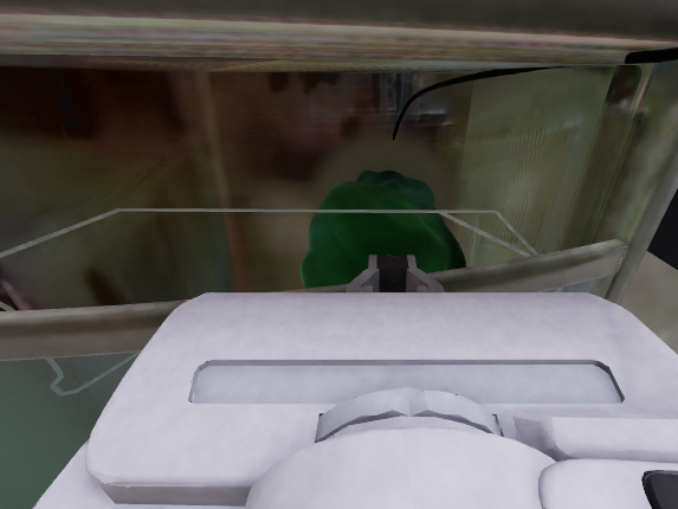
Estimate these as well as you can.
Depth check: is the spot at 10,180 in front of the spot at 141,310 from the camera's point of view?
Nope
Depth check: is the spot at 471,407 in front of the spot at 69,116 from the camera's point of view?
Yep
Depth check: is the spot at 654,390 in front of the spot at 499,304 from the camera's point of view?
Yep
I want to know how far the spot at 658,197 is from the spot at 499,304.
Around 18.0 cm.
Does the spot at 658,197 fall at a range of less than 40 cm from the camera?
Yep
